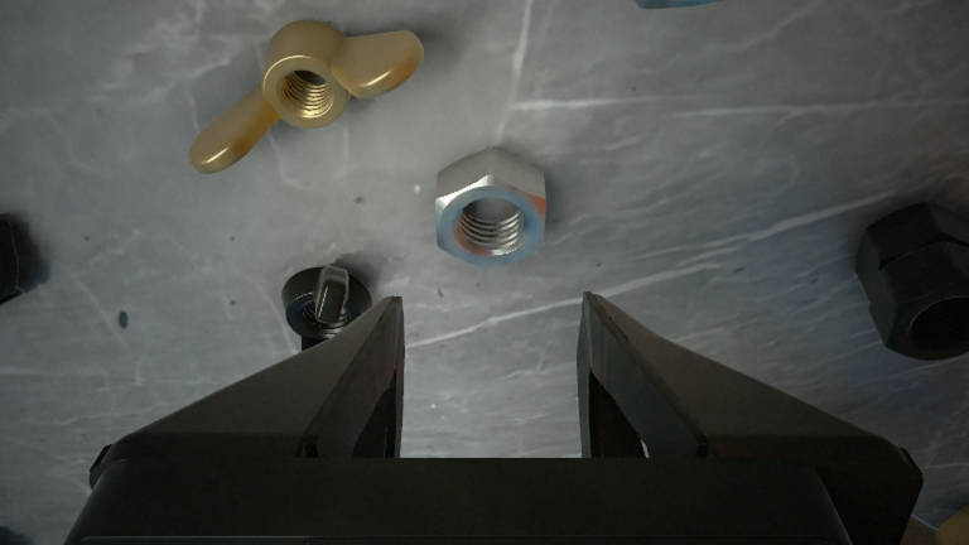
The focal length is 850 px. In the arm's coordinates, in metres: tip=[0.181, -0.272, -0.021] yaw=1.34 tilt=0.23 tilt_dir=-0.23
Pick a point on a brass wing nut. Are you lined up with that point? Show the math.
Brass wing nut: pixel (308, 42)
Where the gripper would land: (491, 199)
Gap right in the image ≈ -0.034 m
Gap up in the image ≈ 0.042 m
Image right, in the arm's axes = (cos(yaw), sin(yaw)) = (cos(1.34), sin(1.34)) = (0.229, 0.973)
Image up, in the arm's axes = (-sin(yaw), cos(yaw)) = (-0.973, 0.229)
Move = gap right * image right + gap up * image up = -0.034 * (0.229, 0.973) + 0.042 * (-0.973, 0.229) = (-0.049, -0.023) m
New position = tip + move = (0.181, -0.272) + (-0.049, -0.023) = (0.132, -0.295) m
Distance to move = sqrt((-0.049)^2 + (-0.023)^2) = 0.054 m
Lined up (within 0.02 m)? 0.054 >= 0.02, so no
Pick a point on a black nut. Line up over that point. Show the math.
Black nut: pixel (877, 237)
Where the gripper would land: (491, 199)
Gap right in the image ≈ 0.087 m
Gap up in the image ≈ -0.006 m
Image right, in the arm's axes = (cos(yaw), sin(yaw)) = (cos(1.34), sin(1.34)) = (0.229, 0.973)
Image up, in the arm's axes = (-sin(yaw), cos(yaw)) = (-0.973, 0.229)
Move = gap right * image right + gap up * image up = 0.087 * (0.229, 0.973) + (-0.006) * (-0.973, 0.229) = (0.026, 0.083) m
New position = tip + move = (0.181, -0.272) + (0.026, 0.083) = (0.207, -0.189) m
Distance to move = sqrt(0.026^2 + 0.083^2) = 0.087 m
Lined up before the move (within 0.02 m)? 0.087 >= 0.02, so no
